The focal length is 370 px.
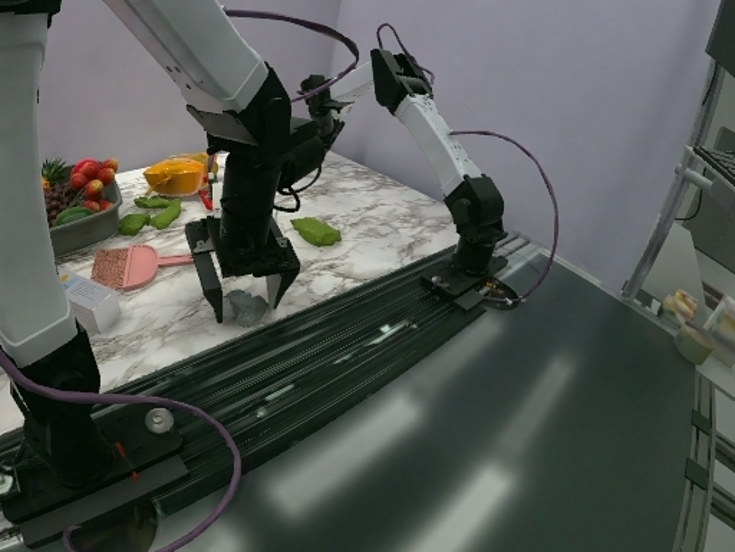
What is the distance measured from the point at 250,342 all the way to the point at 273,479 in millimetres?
177

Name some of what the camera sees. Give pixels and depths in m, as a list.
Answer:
- orange snack bag [161,178]: 0.674 m

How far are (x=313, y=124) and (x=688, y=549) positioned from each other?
26.27 inches

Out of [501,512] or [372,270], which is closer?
[501,512]

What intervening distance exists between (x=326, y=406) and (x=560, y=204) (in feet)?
2.226

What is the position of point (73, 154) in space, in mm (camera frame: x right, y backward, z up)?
(-731, -697, 302)

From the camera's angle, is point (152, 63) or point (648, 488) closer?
point (648, 488)

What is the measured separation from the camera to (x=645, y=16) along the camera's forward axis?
466mm

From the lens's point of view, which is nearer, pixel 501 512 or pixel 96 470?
pixel 96 470

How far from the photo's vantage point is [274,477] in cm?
29.8

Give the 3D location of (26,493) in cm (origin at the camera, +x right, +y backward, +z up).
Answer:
(-29.6, -18.7, -18.9)

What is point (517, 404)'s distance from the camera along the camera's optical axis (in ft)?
1.353

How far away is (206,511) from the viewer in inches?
10.05

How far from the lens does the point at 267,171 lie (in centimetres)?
34.3

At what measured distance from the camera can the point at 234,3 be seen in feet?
2.571

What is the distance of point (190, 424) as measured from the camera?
320 mm

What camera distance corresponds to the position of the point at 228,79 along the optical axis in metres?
0.242

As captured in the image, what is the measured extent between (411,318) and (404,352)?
7.5 centimetres
